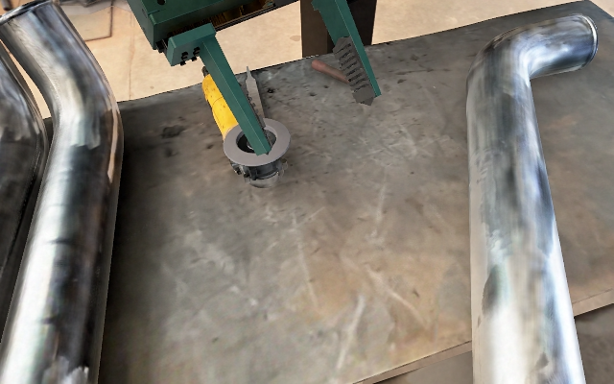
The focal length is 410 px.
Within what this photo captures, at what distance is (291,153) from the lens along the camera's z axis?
2.255ft

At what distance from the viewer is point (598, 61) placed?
81.1 cm

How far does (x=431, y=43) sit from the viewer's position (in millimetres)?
859

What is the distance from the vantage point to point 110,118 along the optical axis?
2.077 ft

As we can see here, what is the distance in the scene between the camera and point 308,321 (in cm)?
52.1

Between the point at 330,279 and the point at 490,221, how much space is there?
21.6cm

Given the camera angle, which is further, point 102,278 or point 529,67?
point 529,67

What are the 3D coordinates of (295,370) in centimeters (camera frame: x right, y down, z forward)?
(-1.3, 21.3, 48.8)

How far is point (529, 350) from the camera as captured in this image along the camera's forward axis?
14.73 inches

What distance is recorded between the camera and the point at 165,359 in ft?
1.633

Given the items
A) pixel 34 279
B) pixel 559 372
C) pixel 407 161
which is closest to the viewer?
pixel 559 372

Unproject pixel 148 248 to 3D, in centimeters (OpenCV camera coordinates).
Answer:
(-22.9, 8.1, 58.7)

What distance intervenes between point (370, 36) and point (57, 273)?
86.0cm

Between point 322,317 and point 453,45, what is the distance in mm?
638

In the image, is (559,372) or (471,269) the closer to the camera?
(559,372)

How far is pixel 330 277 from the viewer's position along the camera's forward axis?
1.818 ft

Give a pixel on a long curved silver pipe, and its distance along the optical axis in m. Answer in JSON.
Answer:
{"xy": [502, 293], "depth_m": 0.419}

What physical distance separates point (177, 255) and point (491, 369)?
1.364 ft
